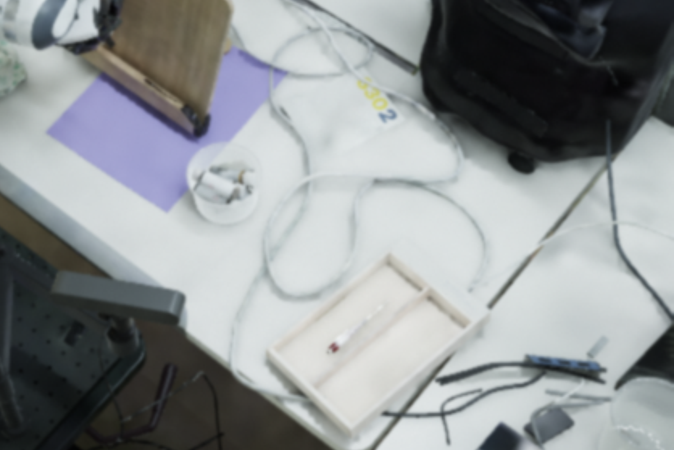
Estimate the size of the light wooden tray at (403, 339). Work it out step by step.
Actual size ≈ 28.6 cm
Edge pixels: (306, 395), (448, 275)
Size in pixels = sqrt((448 - 306)^2 + (395 - 275)^2) = 186 px
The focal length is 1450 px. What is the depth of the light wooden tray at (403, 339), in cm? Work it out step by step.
Depth = focal length * actual size / size in pixels = 1450 * 28.6 / 186 = 223.0 cm
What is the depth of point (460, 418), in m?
2.086
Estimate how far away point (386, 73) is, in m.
2.423
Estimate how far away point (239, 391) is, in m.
2.906
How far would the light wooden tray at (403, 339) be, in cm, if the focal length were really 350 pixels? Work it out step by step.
Depth = focal length * actual size / size in pixels = 350 * 28.6 / 186 = 53.8 cm
